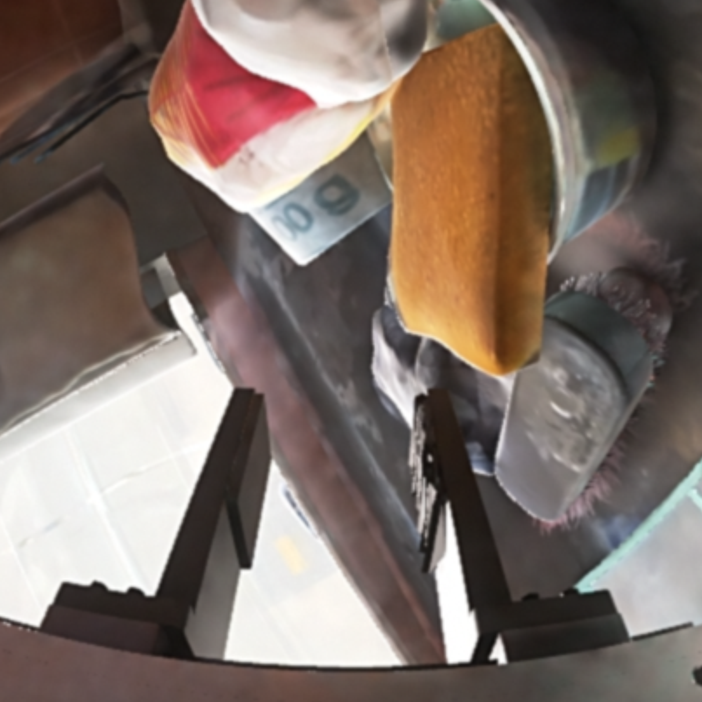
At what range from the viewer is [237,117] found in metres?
0.184

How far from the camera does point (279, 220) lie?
26.8 cm

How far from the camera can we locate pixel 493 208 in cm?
15.0

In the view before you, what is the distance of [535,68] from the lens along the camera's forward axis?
0.123 m

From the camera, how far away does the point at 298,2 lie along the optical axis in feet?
0.259

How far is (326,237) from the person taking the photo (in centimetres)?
26.2

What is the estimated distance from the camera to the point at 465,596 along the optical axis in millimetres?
94

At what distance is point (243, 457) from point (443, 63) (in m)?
0.137

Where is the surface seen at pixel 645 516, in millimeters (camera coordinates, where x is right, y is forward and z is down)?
(181, 288, 106)

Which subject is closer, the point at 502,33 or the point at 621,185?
the point at 502,33

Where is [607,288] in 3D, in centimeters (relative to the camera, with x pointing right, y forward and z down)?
(10.1, 19.4, -2.3)

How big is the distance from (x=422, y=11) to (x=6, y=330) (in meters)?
0.360

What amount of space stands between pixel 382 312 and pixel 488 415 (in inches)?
4.15

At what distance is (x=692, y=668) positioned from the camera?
65mm

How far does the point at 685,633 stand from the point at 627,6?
184 mm

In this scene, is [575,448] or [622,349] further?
[575,448]

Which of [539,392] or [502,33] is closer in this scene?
[502,33]
